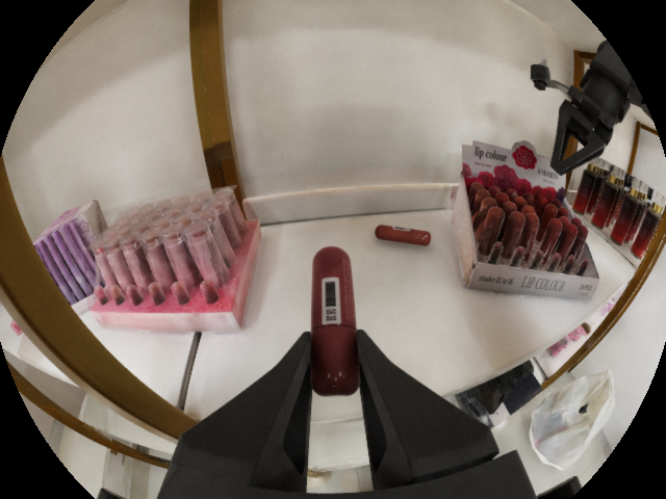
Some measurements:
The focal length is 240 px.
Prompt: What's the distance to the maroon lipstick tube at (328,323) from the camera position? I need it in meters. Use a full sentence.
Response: The maroon lipstick tube at (328,323) appears at a camera distance of 0.099 m.

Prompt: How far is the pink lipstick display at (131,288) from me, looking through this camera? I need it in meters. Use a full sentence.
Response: In this image, the depth of the pink lipstick display at (131,288) is roughly 0.182 m.

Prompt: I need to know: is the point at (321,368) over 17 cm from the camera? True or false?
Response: false

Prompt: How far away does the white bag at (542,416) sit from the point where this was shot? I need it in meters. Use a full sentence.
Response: In camera coordinates, the white bag at (542,416) has a depth of 0.620 m.

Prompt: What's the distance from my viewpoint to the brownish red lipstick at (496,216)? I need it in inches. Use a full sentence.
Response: In camera coordinates, the brownish red lipstick at (496,216) has a depth of 8.9 in.

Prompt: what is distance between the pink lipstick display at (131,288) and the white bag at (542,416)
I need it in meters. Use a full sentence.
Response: Measured in 3D, the distance from the pink lipstick display at (131,288) to the white bag at (542,416) is 1.514 m.

